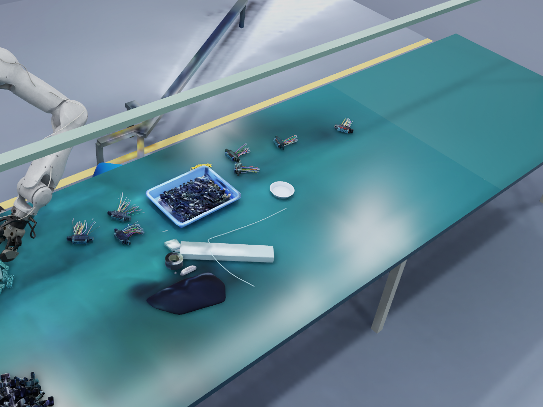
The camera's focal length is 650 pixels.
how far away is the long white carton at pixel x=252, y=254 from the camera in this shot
The camera sees the long white carton at pixel x=252, y=254 at a depth of 2.40 meters.
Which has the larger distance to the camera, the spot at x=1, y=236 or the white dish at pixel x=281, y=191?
In this photo, of the spot at x=1, y=236 and the white dish at pixel x=281, y=191, the more distant one is the white dish at pixel x=281, y=191.
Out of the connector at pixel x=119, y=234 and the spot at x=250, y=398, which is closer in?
When the connector at pixel x=119, y=234 and the spot at x=250, y=398 are compared by distance to the camera, the closer is the connector at pixel x=119, y=234.
